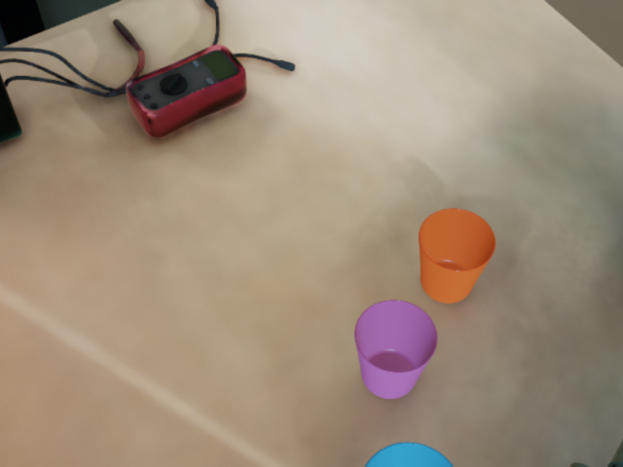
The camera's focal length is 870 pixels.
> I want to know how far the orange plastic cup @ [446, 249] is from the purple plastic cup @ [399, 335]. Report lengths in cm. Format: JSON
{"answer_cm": 12.6}
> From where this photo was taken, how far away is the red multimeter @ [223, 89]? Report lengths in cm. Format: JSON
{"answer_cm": 106.1}
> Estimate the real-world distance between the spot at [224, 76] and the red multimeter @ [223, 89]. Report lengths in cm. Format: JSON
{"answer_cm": 1.8}
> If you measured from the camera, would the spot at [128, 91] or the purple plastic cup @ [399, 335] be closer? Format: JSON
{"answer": "purple plastic cup @ [399, 335]"}
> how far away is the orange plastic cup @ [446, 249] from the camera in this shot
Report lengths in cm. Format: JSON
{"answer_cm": 95.4}
